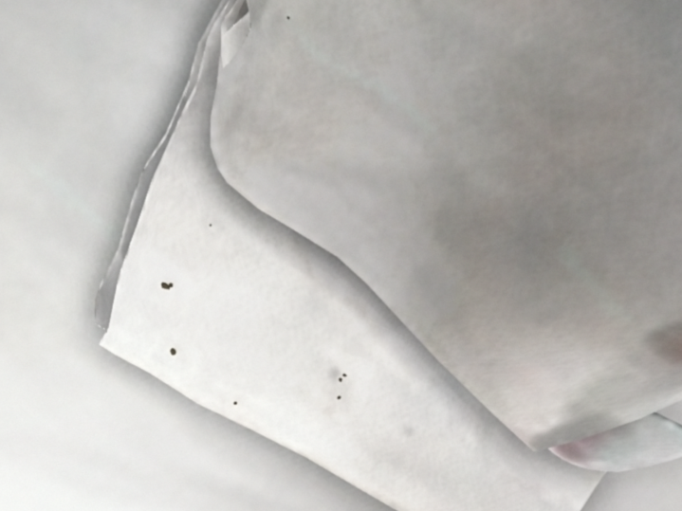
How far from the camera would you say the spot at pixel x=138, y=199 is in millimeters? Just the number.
242
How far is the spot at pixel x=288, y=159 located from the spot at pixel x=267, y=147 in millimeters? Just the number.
6
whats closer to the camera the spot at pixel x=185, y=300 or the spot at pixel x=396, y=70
spot at pixel x=396, y=70
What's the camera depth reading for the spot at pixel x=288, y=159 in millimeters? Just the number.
217
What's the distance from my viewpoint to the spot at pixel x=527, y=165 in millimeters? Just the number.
205
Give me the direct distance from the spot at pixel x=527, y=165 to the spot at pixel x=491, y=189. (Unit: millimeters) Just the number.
9
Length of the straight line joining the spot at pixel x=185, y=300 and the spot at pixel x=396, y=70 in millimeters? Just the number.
82
